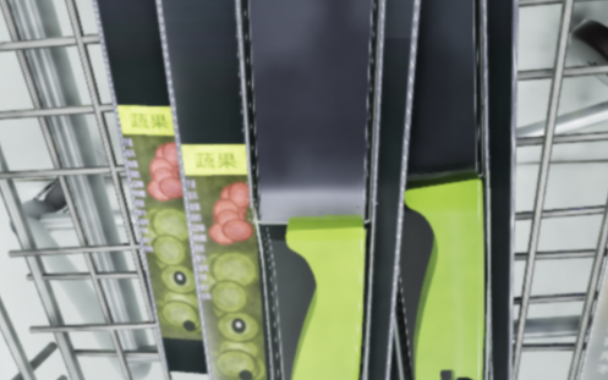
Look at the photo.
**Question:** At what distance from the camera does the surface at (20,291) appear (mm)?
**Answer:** The range from the camera to the surface at (20,291) is 762 mm.

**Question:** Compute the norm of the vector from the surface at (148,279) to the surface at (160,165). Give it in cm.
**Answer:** The segment joining the surface at (148,279) and the surface at (160,165) has a length of 5.7 cm.

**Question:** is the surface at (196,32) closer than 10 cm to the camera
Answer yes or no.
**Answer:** No

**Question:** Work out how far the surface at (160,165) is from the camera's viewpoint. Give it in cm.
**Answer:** The distance from the camera to the surface at (160,165) is 18.9 cm.

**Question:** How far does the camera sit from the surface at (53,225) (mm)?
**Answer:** The surface at (53,225) appears at a camera distance of 560 mm.

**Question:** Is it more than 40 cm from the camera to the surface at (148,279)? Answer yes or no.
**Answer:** No

